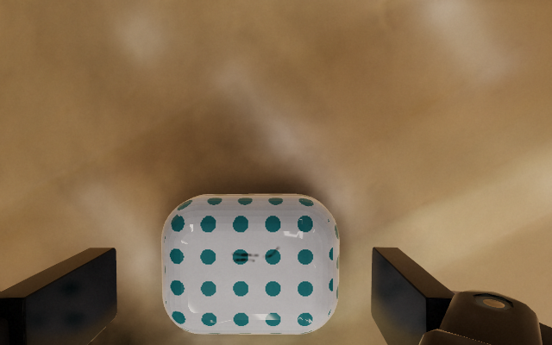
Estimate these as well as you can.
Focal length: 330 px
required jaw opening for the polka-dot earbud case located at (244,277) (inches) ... 2.3
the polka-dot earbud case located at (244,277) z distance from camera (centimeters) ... 10.4
